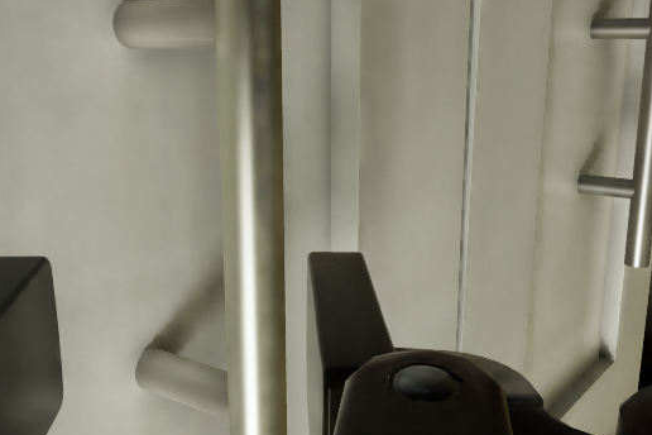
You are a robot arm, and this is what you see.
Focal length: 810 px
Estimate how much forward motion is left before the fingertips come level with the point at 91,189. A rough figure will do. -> 6 cm.
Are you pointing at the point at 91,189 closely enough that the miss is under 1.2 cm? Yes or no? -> No.
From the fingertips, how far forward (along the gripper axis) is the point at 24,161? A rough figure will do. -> 5 cm.
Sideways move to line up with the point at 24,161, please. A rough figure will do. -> Left 3 cm.
